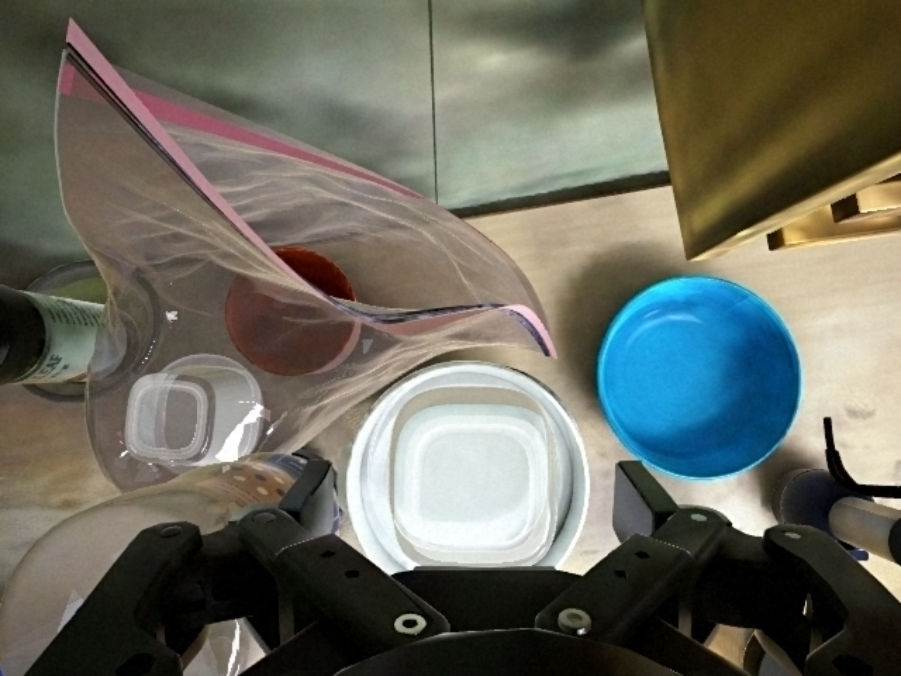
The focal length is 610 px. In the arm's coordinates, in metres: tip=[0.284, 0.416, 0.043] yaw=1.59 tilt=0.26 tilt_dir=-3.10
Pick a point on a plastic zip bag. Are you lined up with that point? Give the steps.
Plastic zip bag: pixel (169, 238)
Going straight down, the gripper lands at: (469, 456)
Offset right in the picture ≈ -0.120 m
Offset up in the picture ≈ 0.086 m
Picture right, in the arm's axes = (cos(yaw), sin(yaw)) = (cos(1.59), sin(1.59)) = (-0.019, 1.000)
Picture up, in the arm's axes = (-sin(yaw), cos(yaw)) = (-1.000, -0.019)
Move = offset right * picture right + offset up * picture up = -0.120 * (-0.019, 1.000) + 0.086 * (-1.000, -0.019) = (-0.084, -0.122) m
Goal = tip + move = (0.284, 0.416) + (-0.084, -0.122) = (0.200, 0.294) m
Length of the move = sqrt((-0.084)^2 + (-0.122)^2) = 0.148 m
Lined up (within 0.02 m)? 0.148 >= 0.02, so no
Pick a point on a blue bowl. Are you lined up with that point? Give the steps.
Blue bowl: pixel (711, 352)
Going straight down, the gripper lands at: (469, 456)
Offset right in the picture ≈ 0.156 m
Offset up in the picture ≈ 0.049 m
Picture right, in the arm's axes = (cos(yaw), sin(yaw)) = (cos(1.59), sin(1.59)) = (-0.019, 1.000)
Picture up, in the arm's axes = (-sin(yaw), cos(yaw)) = (-1.000, -0.019)
Move = offset right * picture right + offset up * picture up = 0.156 * (-0.019, 1.000) + 0.049 * (-1.000, -0.019) = (-0.052, 0.155) m
Goal = tip + move = (0.284, 0.416) + (-0.052, 0.155) = (0.232, 0.571) m
Length of the move = sqrt((-0.052)^2 + 0.155^2) = 0.163 m
Lined up (within 0.02 m)? 0.163 >= 0.02, so no
